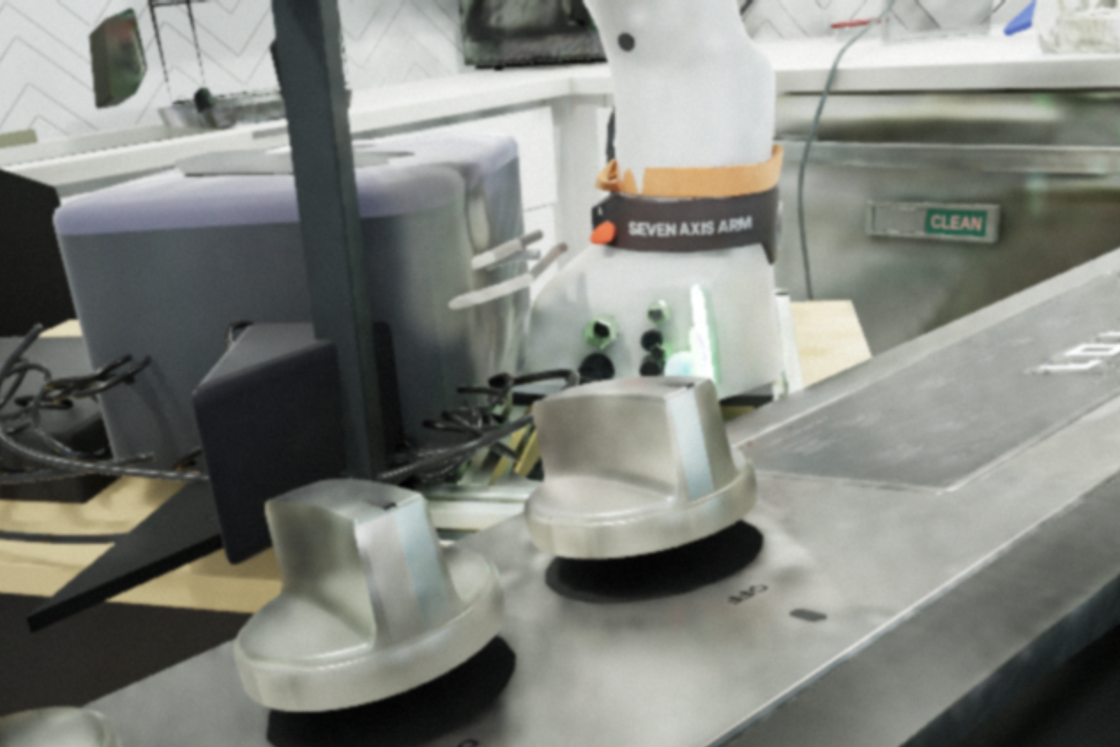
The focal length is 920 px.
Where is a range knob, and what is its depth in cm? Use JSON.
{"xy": [332, 650], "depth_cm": 15.7}
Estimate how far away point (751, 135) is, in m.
0.624
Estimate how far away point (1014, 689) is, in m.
0.127
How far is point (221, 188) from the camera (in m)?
0.587
